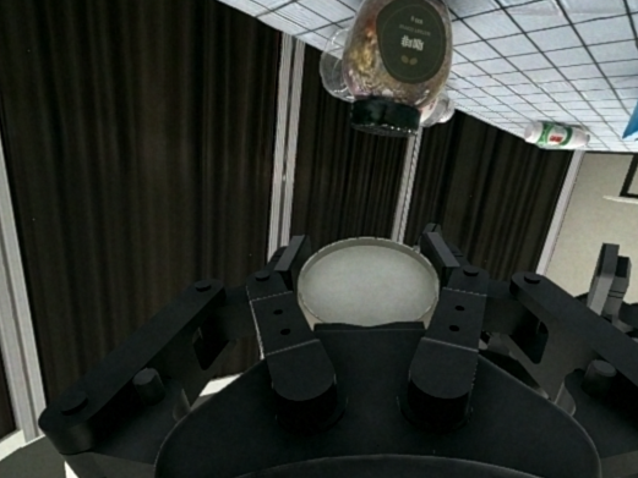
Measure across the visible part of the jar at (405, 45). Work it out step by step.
Actual size: about 8.7 cm
Edges: (346, 36), (452, 53)
Apparent size = sqrt((452 - 346)^2 + (53 - 36)^2) = 107 px
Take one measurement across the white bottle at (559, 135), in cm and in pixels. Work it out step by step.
Actual size: about 11.9 cm
Edges: (525, 130), (588, 140)
Apparent size = sqrt((588 - 525)^2 + (140 - 130)^2) = 64 px
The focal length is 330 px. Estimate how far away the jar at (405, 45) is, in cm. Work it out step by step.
Distance = focal length * actual size / apparent size = 330 * 8.7 / 107 = 26.8 cm
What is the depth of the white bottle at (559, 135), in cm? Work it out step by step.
Distance = focal length * actual size / apparent size = 330 * 11.9 / 64 = 61.4 cm
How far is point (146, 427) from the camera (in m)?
0.072
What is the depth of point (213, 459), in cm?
5.8
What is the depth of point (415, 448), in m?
0.059
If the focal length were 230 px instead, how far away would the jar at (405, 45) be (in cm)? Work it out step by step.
Distance = focal length * actual size / apparent size = 230 * 8.7 / 107 = 18.7 cm
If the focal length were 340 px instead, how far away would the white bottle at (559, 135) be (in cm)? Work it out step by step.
Distance = focal length * actual size / apparent size = 340 * 11.9 / 64 = 63.2 cm
